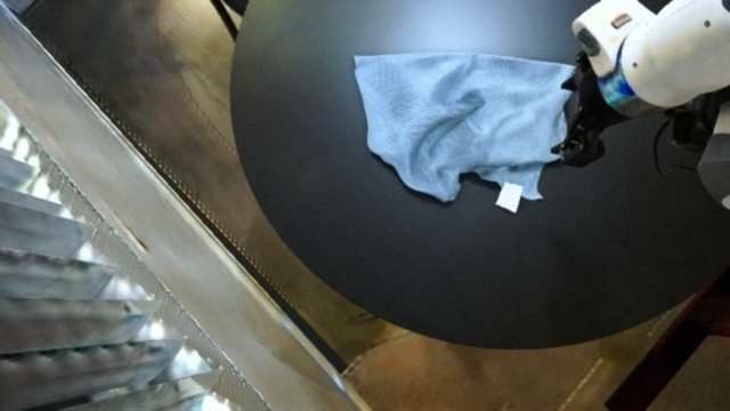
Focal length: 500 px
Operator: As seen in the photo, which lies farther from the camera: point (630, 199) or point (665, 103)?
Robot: Point (630, 199)
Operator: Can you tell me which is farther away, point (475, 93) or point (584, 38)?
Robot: Point (475, 93)
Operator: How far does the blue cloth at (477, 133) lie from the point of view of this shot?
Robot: 36.2 in
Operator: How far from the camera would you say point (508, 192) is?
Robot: 35.6 in
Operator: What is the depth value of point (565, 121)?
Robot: 35.9 in
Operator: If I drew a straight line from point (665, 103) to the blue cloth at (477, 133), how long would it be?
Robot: 17.7 in
